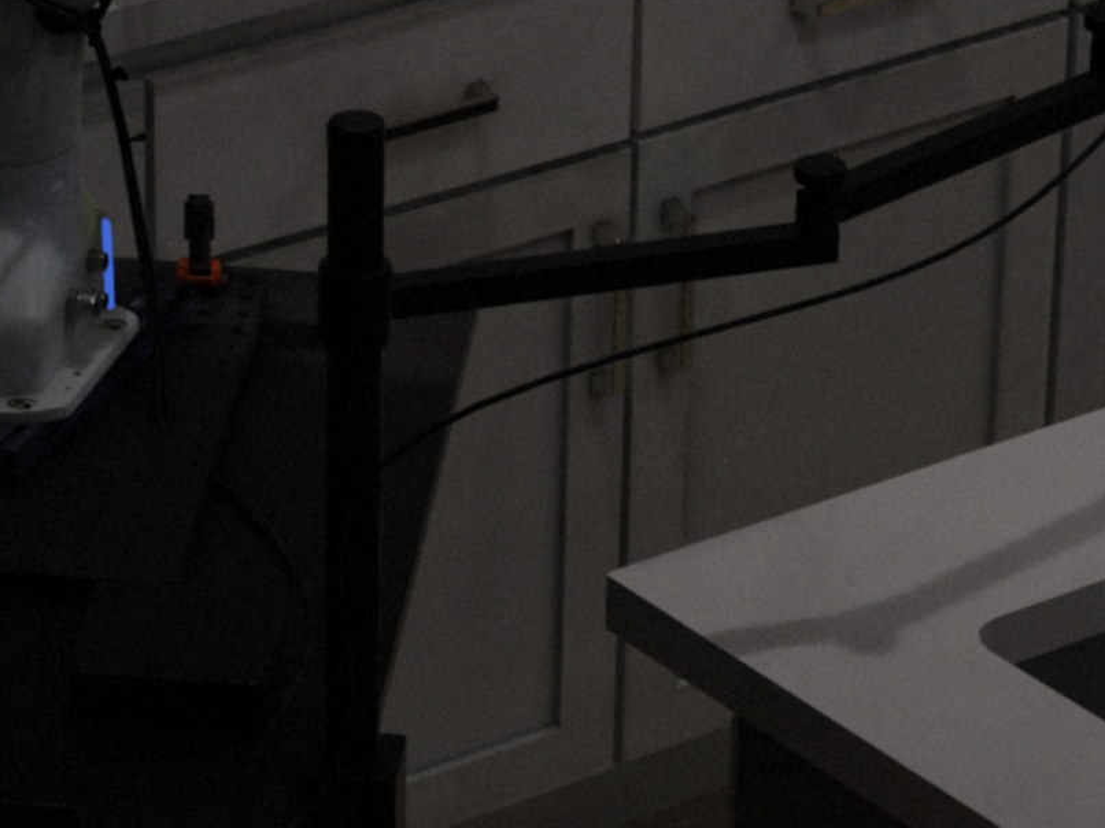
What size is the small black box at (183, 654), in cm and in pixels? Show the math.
Real size ≈ 12.7 cm
Edge pixels: (75, 647), (279, 662)
Size in pixels = sqrt((279 - 75)^2 + (662 - 647)^2) = 205 px
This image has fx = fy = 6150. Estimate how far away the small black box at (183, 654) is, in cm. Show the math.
Distance = focal length * real size / size in pixels = 6150 * 12.7 / 205 = 381.0 cm
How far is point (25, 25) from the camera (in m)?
4.028
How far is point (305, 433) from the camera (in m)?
4.121
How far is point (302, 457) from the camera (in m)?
4.090
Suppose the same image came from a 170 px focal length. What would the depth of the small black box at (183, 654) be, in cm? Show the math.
Distance = focal length * real size / size in pixels = 170 * 12.7 / 205 = 10.5 cm
